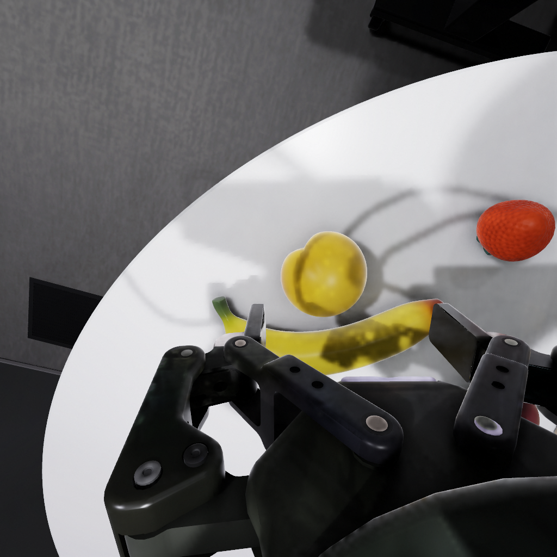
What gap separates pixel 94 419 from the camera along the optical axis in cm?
30.0

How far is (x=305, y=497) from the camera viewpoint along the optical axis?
6.1 cm

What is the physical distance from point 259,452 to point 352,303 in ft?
0.674

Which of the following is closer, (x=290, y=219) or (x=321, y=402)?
(x=321, y=402)

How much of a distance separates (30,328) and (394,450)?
1417mm

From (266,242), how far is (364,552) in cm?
21.4

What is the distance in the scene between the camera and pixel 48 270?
3.432 feet

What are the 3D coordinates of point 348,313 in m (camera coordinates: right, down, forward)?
(0.060, 0.030, 0.261)

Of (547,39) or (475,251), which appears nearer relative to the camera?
(475,251)

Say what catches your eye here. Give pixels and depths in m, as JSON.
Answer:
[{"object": "red orange small fruit", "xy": [536, 228], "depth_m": 0.188}, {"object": "yellow round fruit", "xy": [322, 272], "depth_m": 0.195}]

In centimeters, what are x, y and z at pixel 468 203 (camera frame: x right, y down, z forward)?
(14.3, -5.6, 23.0)

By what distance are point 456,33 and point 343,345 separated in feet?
2.782

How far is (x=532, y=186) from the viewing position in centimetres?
22.6

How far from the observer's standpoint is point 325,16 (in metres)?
0.799

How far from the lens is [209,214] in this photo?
9.21 inches

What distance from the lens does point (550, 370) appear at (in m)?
0.105

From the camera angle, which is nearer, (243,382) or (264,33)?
(243,382)

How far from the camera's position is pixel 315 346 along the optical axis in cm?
23.6
